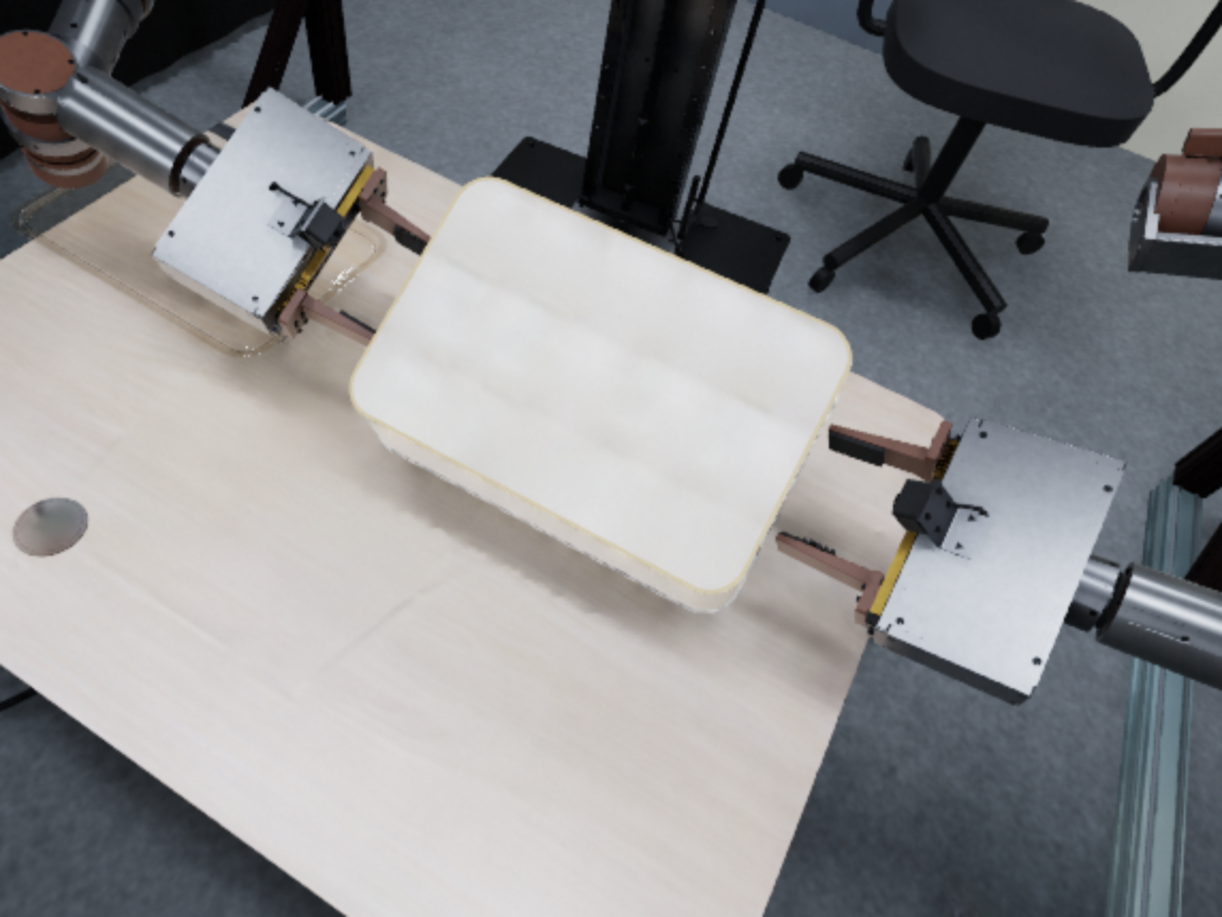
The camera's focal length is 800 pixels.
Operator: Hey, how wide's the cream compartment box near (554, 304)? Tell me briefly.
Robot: About 197 millimetres.
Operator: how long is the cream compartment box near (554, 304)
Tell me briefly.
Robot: around 283 millimetres
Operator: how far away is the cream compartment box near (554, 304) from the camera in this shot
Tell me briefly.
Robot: I'd say 516 millimetres.
